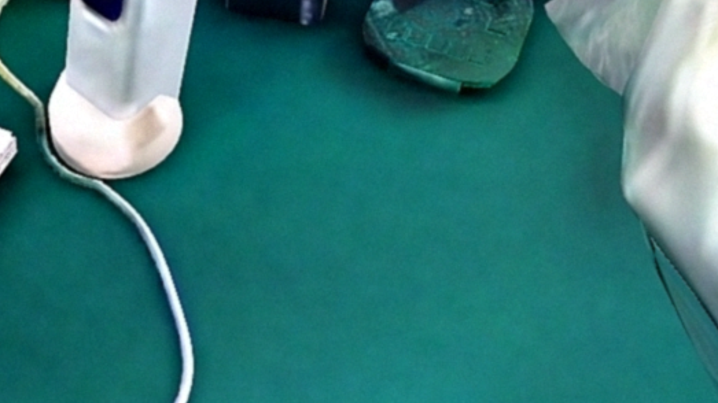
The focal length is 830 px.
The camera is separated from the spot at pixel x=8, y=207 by 370 mm.
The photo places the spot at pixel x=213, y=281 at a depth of 364 mm.
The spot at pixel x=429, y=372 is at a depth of 354 mm.
